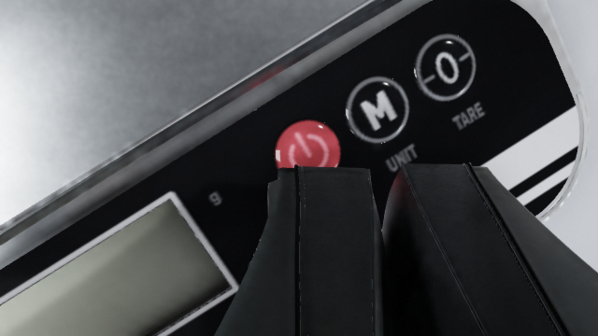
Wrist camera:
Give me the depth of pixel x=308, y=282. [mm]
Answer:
Approximately 70 millimeters
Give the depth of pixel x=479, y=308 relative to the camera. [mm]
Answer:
Approximately 61 millimeters
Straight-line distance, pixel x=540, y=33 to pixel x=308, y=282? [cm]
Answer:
Approximately 7.2 centimeters
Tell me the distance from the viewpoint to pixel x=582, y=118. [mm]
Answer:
Approximately 120 millimeters
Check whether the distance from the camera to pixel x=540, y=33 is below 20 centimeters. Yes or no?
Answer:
Yes
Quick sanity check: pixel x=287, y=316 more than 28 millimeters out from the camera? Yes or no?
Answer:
Yes
